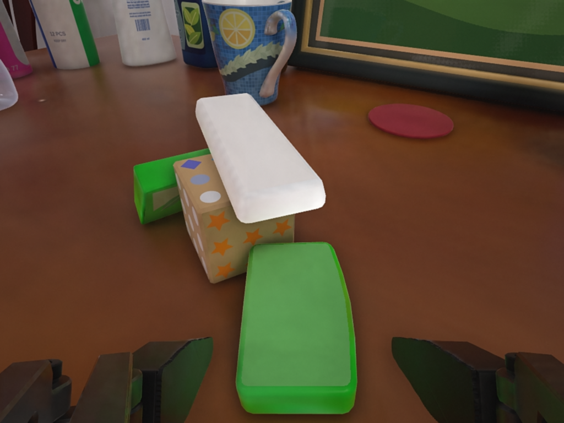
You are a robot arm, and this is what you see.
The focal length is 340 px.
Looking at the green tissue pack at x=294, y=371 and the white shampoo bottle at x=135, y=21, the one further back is the white shampoo bottle.
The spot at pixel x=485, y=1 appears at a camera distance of 38.7 centimeters.
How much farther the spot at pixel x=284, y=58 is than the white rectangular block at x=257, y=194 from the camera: 19.3 centimeters.
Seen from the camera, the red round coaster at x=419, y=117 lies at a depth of 37.3 centimeters.
